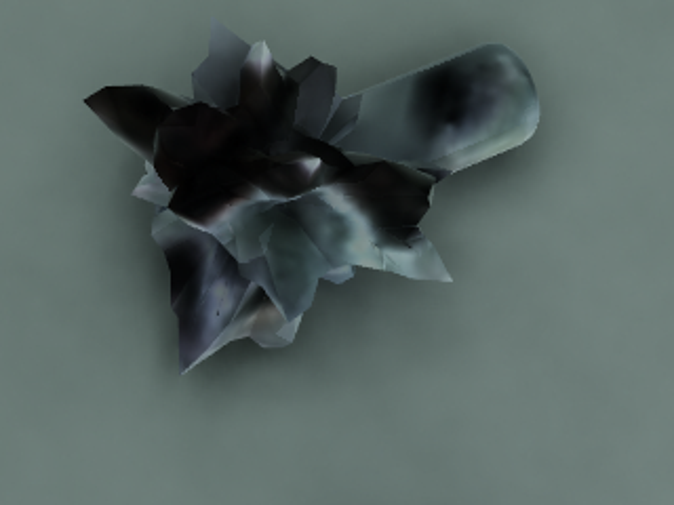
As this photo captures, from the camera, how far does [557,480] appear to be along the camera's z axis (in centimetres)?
36.2

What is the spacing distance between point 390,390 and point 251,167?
0.08m

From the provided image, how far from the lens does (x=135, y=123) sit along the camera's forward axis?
1.053 feet

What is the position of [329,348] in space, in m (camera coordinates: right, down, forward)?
(-0.002, 0.025, 0.367)

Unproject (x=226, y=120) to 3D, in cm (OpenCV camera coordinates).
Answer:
(-2.4, -2.9, 32.0)

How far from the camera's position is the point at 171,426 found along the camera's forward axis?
360 mm

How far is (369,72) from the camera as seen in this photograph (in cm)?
38.7

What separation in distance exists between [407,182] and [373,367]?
0.06 m

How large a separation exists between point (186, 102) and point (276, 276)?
0.146ft

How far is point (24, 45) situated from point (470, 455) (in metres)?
0.16

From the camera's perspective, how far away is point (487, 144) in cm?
36.1

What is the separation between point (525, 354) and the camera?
37.0 centimetres

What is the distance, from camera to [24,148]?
1.236ft

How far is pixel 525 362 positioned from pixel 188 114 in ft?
0.38

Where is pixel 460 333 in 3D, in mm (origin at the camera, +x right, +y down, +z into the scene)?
(32, 21, 370)

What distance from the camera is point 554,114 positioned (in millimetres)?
387

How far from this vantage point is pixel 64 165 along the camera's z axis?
37.6cm
